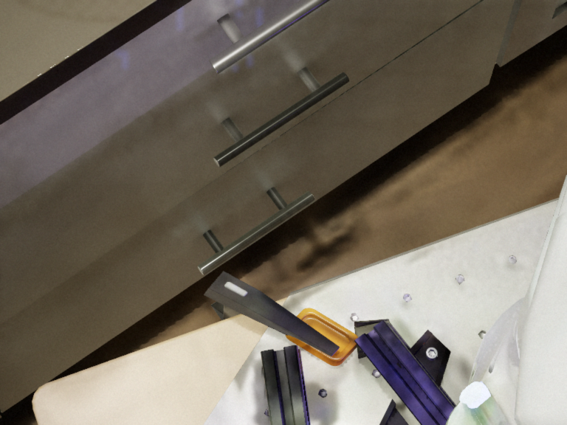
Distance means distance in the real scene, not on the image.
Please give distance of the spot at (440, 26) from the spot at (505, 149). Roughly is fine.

About 0.4 meters apart.

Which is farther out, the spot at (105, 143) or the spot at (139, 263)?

Farther: the spot at (139, 263)

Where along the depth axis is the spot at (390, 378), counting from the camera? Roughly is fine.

Around 1.5 meters.

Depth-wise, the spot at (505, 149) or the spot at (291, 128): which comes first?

The spot at (291, 128), I think.

